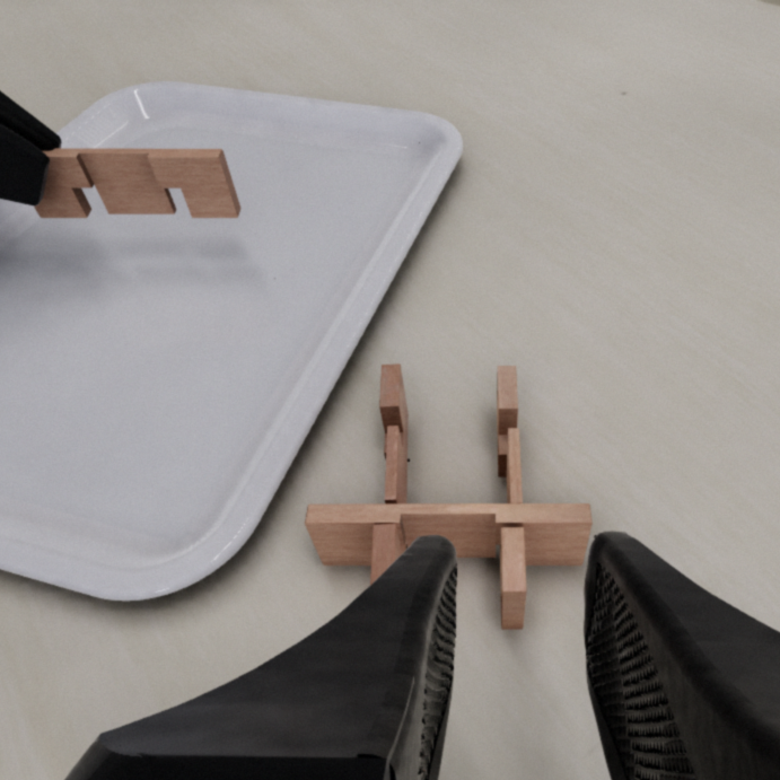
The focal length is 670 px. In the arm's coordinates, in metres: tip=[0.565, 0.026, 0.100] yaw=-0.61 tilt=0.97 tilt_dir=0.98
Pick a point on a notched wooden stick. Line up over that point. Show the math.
Notched wooden stick: at (132, 169)
Where the gripper would land: (512, 701)
Error right in the image ≈ -0.132 m
Error up in the image ≈ 0.171 m
Image right, in the arm's axes = (cos(yaw), sin(yaw)) = (cos(-0.61), sin(-0.61)) = (0.820, -0.573)
Image up, in the arm's axes = (-sin(yaw), cos(yaw)) = (0.573, 0.820)
Move = error right × image right + error up × image up = -0.132 × (0.820, -0.573) + 0.171 × (0.573, 0.820) = (-0.010, 0.216) m
Goal = tip + move = (0.565, 0.026) + (-0.010, 0.216) = (0.555, 0.242) m
Distance to move = √((-0.010)² + 0.216²) = 0.216 m
Lined up before moving (within 0.02 m)? 0.216 ≥ 0.02, so no
